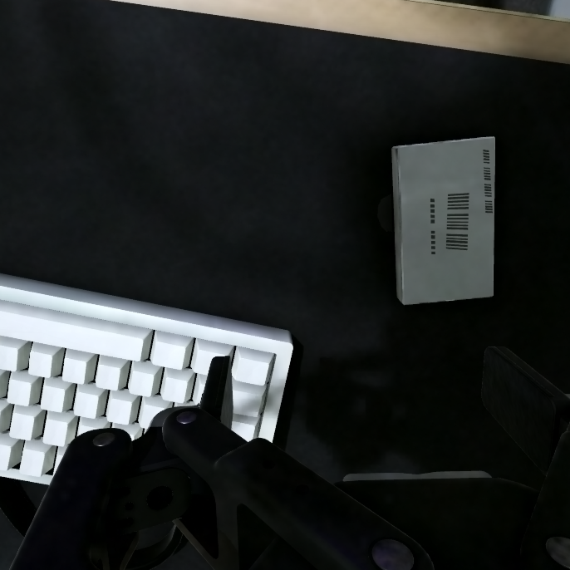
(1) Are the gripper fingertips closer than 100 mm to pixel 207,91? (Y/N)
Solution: N
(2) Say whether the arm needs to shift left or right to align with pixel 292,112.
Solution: Left
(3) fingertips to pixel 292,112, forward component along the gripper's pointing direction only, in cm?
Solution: 10.5 cm
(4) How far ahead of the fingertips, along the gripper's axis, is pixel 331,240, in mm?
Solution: 106 mm
